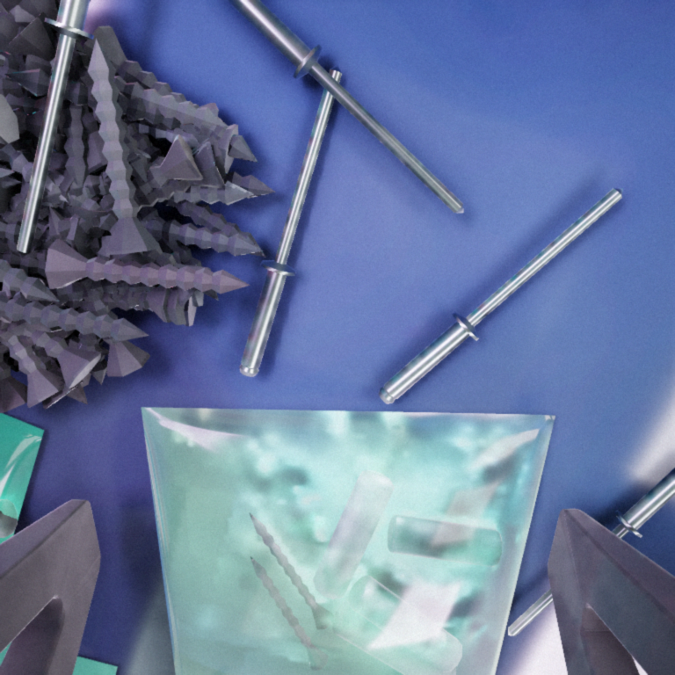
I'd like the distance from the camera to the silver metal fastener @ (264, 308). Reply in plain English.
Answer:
I'd say 10 cm.
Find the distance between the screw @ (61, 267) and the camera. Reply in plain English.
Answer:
It's about 9 cm away.
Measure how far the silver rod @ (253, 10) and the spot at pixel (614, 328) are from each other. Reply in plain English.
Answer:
About 7 cm, straight-line.
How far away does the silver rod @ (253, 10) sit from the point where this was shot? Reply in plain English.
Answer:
The depth is 9 cm.
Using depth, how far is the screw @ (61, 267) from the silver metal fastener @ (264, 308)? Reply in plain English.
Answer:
About 3 cm apart.
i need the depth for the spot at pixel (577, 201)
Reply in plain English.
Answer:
About 10 cm from the camera.
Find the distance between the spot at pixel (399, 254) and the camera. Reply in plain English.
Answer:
10 cm from the camera.
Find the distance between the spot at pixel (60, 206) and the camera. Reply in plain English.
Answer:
The spot at pixel (60, 206) sits about 9 cm away.
